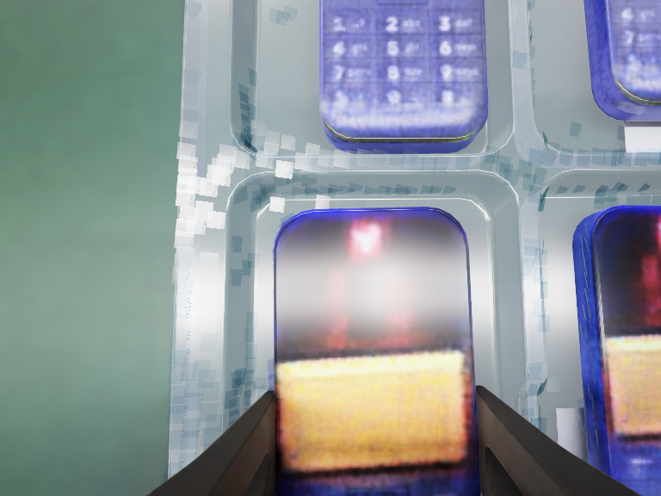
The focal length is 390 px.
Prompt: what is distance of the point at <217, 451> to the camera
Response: 7.5 centimeters

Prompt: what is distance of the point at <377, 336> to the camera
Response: 9.9 centimeters

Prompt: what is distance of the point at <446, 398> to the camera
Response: 9.6 centimeters

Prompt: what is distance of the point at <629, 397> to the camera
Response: 10.3 centimeters

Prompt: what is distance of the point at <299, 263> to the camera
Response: 10.3 centimeters

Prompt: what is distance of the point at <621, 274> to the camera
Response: 10.7 centimeters

